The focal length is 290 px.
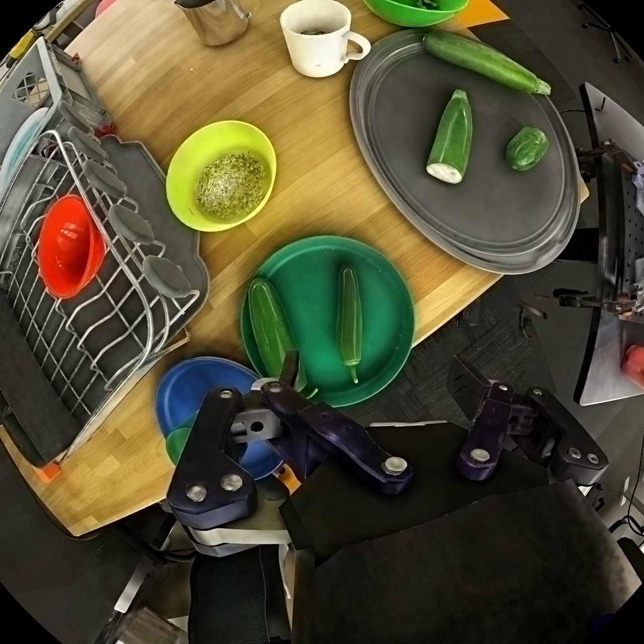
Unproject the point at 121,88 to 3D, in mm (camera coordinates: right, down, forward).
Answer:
(-309, -359, 253)

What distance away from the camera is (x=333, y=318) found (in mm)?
310

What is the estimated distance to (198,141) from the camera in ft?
0.795

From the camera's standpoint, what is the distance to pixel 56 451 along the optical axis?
0.757ft

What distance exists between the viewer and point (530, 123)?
9.80 inches

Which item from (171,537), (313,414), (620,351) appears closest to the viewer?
(313,414)

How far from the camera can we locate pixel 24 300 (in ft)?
0.906

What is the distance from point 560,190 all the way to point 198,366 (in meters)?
0.540

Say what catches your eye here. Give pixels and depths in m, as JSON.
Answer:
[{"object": "long green vegetable", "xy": [467, 51], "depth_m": 0.202}, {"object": "white mug", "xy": [333, 59], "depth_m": 0.221}, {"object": "cut green vegetable", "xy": [456, 127], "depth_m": 0.227}, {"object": "red bowl", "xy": [67, 273], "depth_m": 0.237}, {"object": "grey dish rack", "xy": [171, 286], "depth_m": 0.186}, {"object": "yellow-green bowl", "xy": [196, 161], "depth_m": 0.265}]

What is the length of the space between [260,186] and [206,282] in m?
0.119

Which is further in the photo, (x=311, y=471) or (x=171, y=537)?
(x=171, y=537)

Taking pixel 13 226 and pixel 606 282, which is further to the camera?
pixel 606 282

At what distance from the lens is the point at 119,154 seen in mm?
258

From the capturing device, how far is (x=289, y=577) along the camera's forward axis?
116.1 cm

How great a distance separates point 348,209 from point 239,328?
0.594ft

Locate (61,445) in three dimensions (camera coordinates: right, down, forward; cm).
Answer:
(-35.4, 16.8, 24.5)

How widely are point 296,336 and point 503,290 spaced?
1.086m

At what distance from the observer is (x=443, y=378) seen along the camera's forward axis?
1118 millimetres
